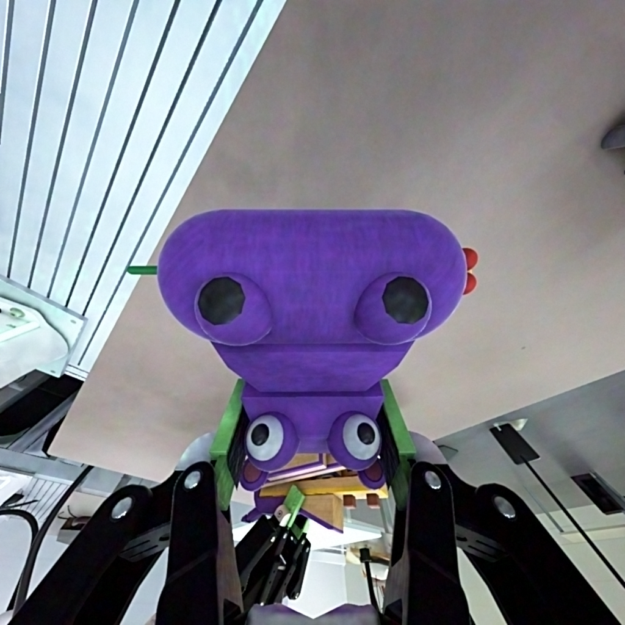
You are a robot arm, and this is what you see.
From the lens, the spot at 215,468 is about 2.7 inches away.
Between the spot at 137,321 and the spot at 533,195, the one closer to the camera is the spot at 533,195.
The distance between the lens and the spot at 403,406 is 13.7 inches.
